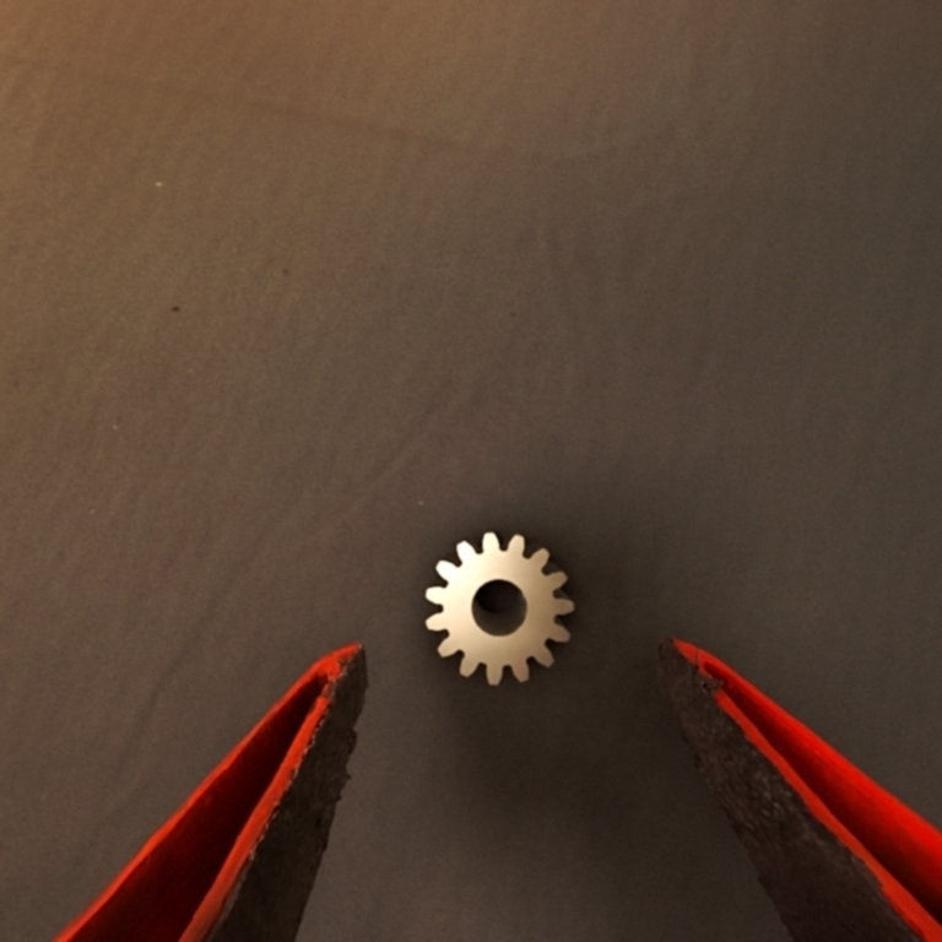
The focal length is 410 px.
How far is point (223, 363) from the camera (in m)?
0.15
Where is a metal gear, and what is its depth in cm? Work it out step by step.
Position in the image: (524, 622)
Endpoints: (463, 675), (535, 542)
Apparent size = √((535 - 463)² + (675 - 542)²) = 151 px
Real size ≈ 4.4 cm
Depth = focal length · real size / apparent size = 410 · 4.4 / 151 = 11.9 cm
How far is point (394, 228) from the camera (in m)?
0.16
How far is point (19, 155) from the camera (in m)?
0.16
